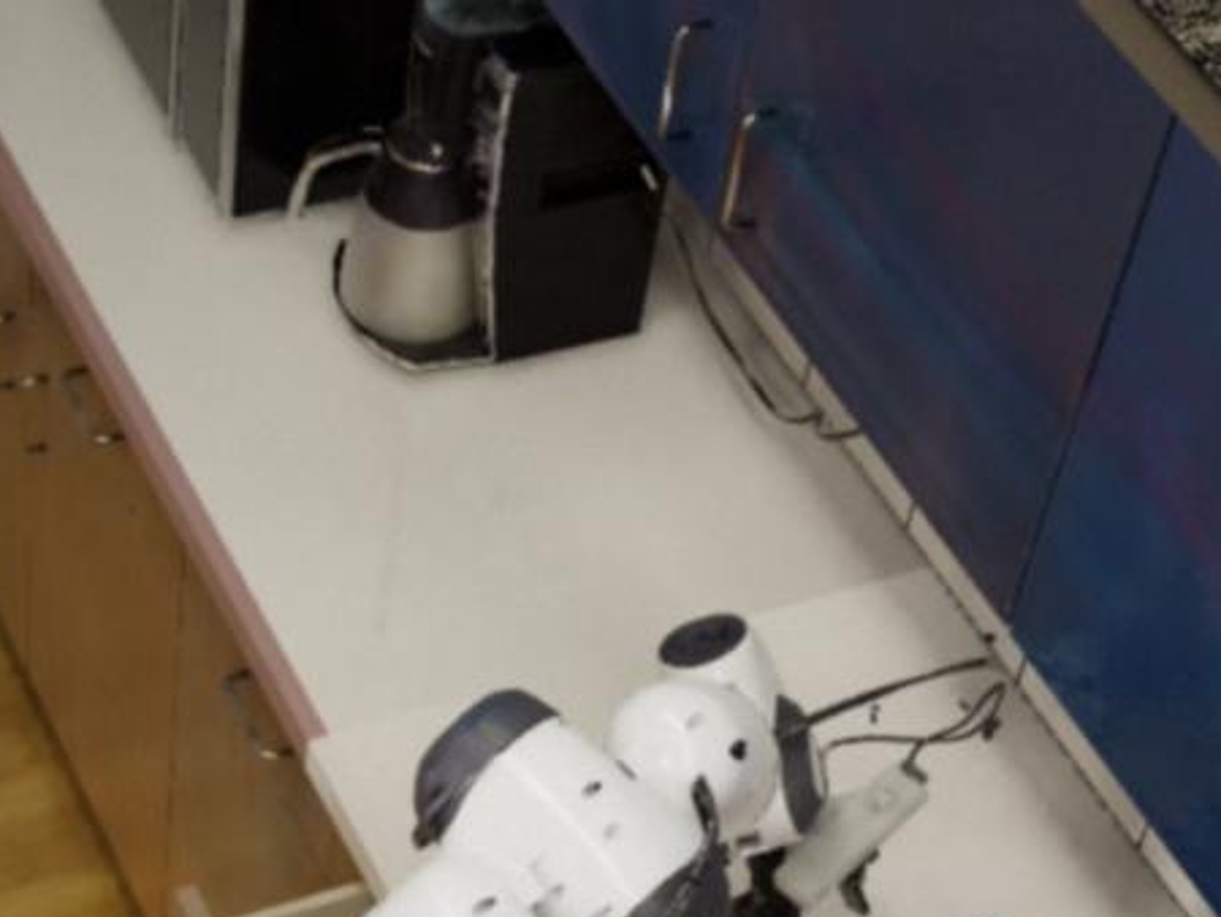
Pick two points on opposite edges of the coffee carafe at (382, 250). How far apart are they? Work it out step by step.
Actual size ≈ 20.6 cm
Edges: (369, 127), (392, 338)
Size in the image = √((392 − 369)² + (338 − 127)²) = 212 px
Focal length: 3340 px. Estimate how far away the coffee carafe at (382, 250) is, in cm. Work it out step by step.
Distance from the camera = focal length × actual size ÷ size in the image = 3340 × 20.6 ÷ 212 = 324.5 cm
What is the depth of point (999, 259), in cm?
213.5
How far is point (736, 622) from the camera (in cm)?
245.8
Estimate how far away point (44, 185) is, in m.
3.34
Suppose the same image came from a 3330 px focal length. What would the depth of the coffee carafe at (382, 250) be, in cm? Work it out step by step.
Distance from the camera = focal length × actual size ÷ size in the image = 3330 × 20.6 ÷ 212 = 323.6 cm
